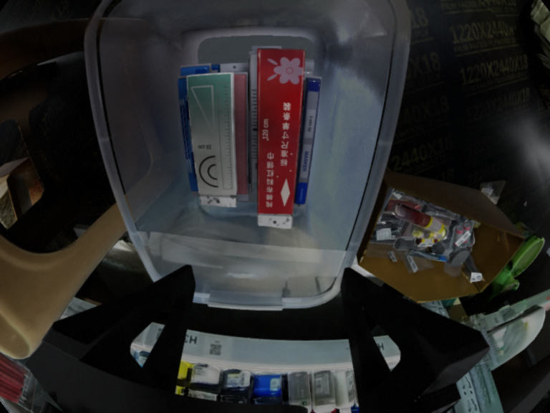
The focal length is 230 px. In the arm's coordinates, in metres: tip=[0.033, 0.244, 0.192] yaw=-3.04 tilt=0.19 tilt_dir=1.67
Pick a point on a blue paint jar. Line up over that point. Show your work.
Blue paint jar: pixel (258, 381)
Spot straight below the gripper: (272, 130)
Offset right in the image ~ -0.017 m
Offset up in the image ~ -0.349 m
Image right, in the arm's axes = (cos(yaw), sin(yaw)) = (cos(-3.04), sin(-3.04)) = (-0.995, -0.101)
Image up, in the arm's axes = (-sin(yaw), cos(yaw)) = (0.101, -0.995)
Move = offset right * image right + offset up * image up = -0.017 * (-0.995, -0.101) + (-0.349) * (0.101, -0.995) = (-0.018, 0.349) m
New position = tip + move = (0.033, 0.244) + (-0.018, 0.349) = (0.015, 0.593) m
Length of the move = sqrt((-0.018)**2 + 0.349**2) = 0.349 m
Lined up before moving (within 0.02 m)? 0.349 >= 0.02, so no
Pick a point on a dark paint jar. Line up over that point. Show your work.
Dark paint jar: pixel (242, 380)
Spot straight below the gripper: (272, 130)
Offset right in the image ~ -0.047 m
Offset up in the image ~ -0.340 m
Image right, in the arm's axes = (cos(yaw), sin(yaw)) = (cos(-3.04), sin(-3.04)) = (-0.995, -0.101)
Image up, in the arm's axes = (-sin(yaw), cos(yaw)) = (0.101, -0.995)
Move = offset right * image right + offset up * image up = -0.047 * (-0.995, -0.101) + (-0.340) * (0.101, -0.995) = (0.012, 0.343) m
New position = tip + move = (0.033, 0.244) + (0.012, 0.343) = (0.045, 0.587) m
Length of the move = sqrt(0.012**2 + 0.343**2) = 0.343 m
Lined up before moving (within 0.02 m)? 0.343 >= 0.02, so no
